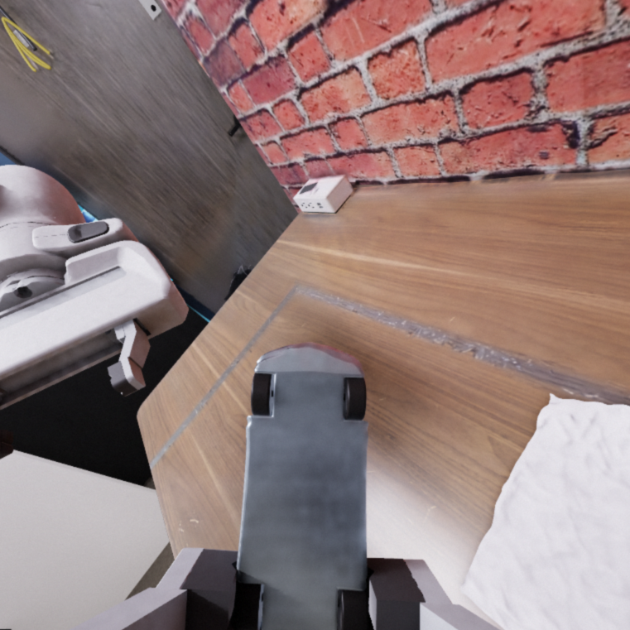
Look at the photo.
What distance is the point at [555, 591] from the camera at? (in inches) That's 8.9 inches.
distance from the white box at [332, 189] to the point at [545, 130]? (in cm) About 39.1 centimetres.
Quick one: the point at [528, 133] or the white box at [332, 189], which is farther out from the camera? That would be the white box at [332, 189].
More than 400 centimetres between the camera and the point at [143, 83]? No.
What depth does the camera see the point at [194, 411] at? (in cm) The camera is 61.2 centimetres from the point at [194, 411].
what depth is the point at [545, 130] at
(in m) Estimated at 0.436 metres.
